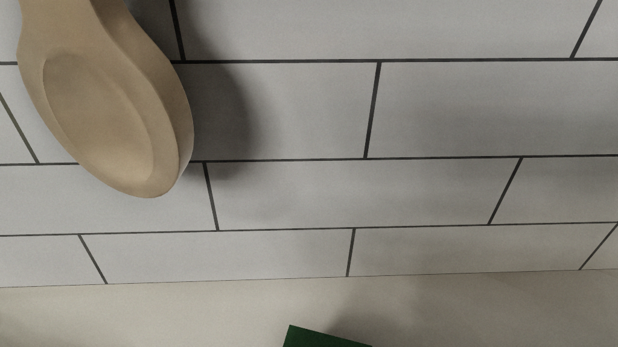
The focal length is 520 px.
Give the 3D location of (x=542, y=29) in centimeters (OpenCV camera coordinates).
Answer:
(5.6, -3.5, 12.5)

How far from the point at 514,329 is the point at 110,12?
0.182 metres

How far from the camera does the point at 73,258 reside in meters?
0.195

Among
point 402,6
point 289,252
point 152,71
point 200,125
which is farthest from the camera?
point 289,252

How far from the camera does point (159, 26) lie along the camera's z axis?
0.121m

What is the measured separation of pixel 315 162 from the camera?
15.9 centimetres

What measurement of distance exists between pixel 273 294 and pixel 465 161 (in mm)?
95

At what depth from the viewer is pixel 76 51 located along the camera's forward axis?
9.7 centimetres

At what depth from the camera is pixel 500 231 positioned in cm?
19.2

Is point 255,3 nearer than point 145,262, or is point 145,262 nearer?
point 255,3

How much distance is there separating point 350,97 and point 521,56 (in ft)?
0.146

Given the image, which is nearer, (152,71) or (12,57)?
(152,71)

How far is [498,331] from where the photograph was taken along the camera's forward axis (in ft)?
0.657

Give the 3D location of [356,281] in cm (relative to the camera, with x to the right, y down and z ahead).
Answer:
(2.0, 4.4, 21.3)

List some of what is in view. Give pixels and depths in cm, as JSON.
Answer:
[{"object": "wooden spoon", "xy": [125, 115], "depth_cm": 11.2}]

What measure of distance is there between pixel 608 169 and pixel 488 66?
0.218ft

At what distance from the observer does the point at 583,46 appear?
0.129 m

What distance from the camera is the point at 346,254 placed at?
20.1 cm
